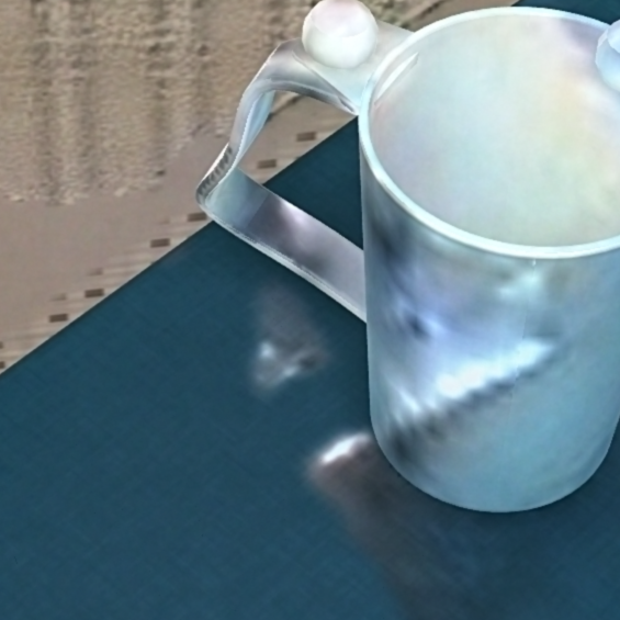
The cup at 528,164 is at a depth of sixty-one centimetres.
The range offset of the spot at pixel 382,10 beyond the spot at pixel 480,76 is seventy-four centimetres.
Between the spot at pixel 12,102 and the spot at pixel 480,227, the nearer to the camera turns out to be the spot at pixel 480,227.
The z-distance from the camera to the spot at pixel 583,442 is sixty centimetres.
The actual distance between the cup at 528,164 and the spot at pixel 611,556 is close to ten centimetres.
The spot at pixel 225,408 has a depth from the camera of sixty-four centimetres.
